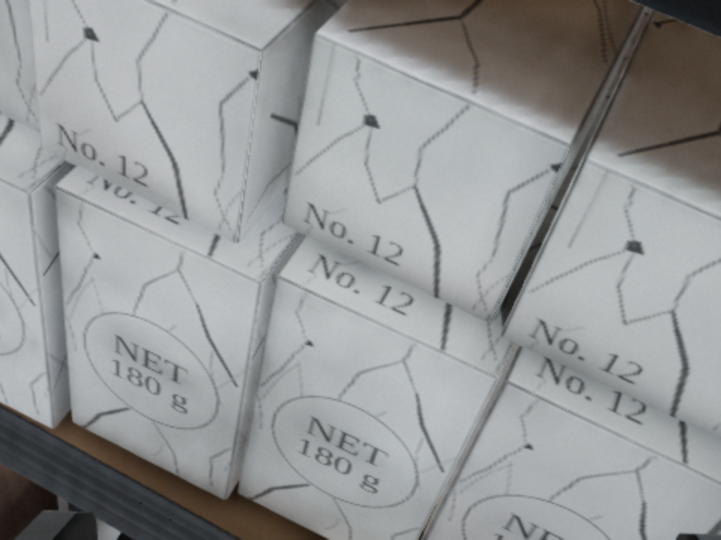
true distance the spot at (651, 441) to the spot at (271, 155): 5.7 inches
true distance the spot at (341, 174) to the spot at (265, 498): 6.6 inches
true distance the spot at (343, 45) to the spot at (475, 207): 2.3 inches
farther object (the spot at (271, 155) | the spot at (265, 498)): the spot at (265, 498)
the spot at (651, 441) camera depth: 11.1 inches
